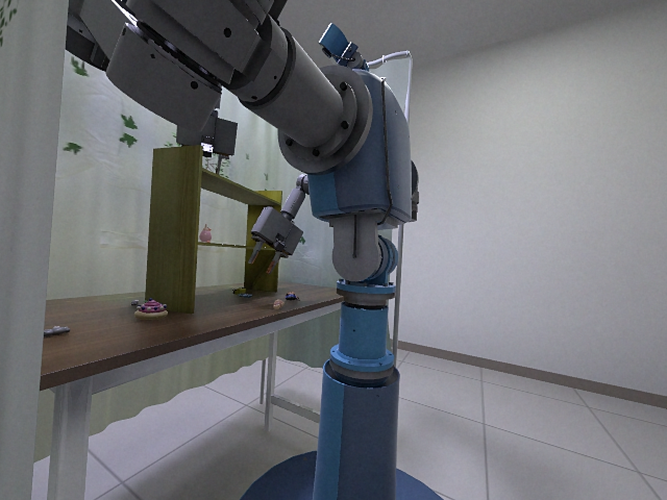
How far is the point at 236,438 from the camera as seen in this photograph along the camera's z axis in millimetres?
1237

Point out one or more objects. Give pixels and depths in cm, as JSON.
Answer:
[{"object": "pink toy", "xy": [151, 311], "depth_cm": 52.5}]

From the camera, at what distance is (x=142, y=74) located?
0.707ft

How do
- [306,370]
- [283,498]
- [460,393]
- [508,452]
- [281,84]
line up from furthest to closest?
[306,370]
[460,393]
[508,452]
[283,498]
[281,84]

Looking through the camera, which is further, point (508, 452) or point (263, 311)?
point (508, 452)

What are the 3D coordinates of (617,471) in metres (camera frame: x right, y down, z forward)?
(1.268, 0.989, 1.165)

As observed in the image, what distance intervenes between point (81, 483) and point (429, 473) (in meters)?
1.223

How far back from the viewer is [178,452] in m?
1.130

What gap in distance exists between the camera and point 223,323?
53.9 centimetres

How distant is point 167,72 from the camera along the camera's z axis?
0.714ft

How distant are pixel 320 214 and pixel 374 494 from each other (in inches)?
20.55

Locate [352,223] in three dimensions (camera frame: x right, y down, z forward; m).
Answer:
(0.037, -0.051, 0.504)

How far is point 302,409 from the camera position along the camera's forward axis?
120.3 centimetres

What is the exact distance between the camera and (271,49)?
0.253 m

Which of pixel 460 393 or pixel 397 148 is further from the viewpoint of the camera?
pixel 460 393

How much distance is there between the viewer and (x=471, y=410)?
157.4 cm

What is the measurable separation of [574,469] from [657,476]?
349 mm

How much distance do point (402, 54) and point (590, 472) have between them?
2.028 metres
